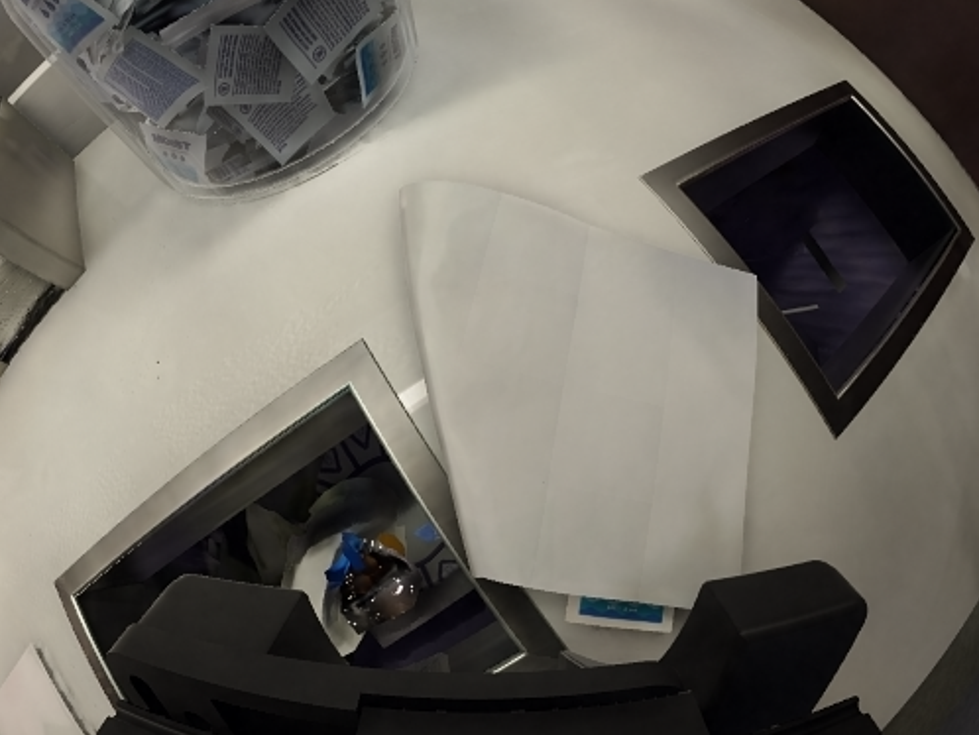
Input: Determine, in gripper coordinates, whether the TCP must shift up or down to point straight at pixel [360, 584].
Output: Down.
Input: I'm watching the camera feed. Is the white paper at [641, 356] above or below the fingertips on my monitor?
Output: Above.
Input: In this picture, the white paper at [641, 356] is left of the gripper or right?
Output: Right.
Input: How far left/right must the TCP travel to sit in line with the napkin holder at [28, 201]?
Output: Left: 33.2 cm.
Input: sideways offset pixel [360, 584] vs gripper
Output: Left: 10.3 cm.
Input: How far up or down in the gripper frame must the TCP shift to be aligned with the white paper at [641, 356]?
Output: Up: 8.2 cm.
